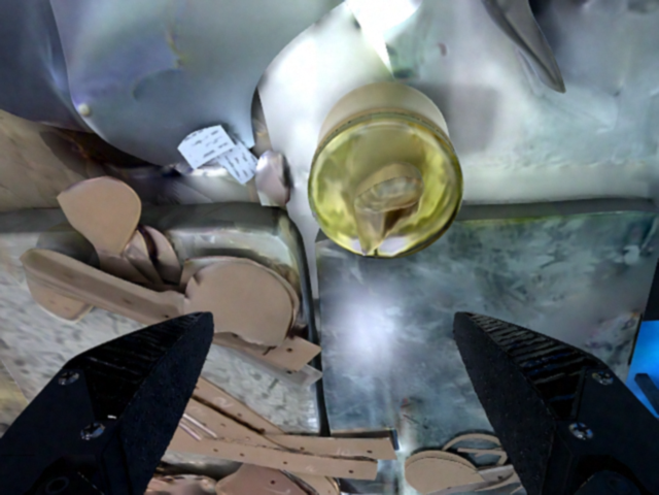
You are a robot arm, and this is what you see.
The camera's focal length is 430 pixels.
<question>If I'm looking through this camera, how far away is the hammer at (507, 13)? (in cm) A rough figure will do.</question>
<answer>Maybe 23 cm.</answer>
<question>distance from camera to the spot at (387, 257)? (in cm) A rough figure will do.</question>
<answer>It's roughly 25 cm from the lens.</answer>
<question>How far does the camera sit from the small paper labels at (239, 156)? (in cm) A rough figure will do.</question>
<answer>About 32 cm from the camera.</answer>
<question>Work out how far the spot at (439, 459) is from the camera's viewpoint. (in cm) A rough figure will do.</question>
<answer>42 cm, roughly.</answer>
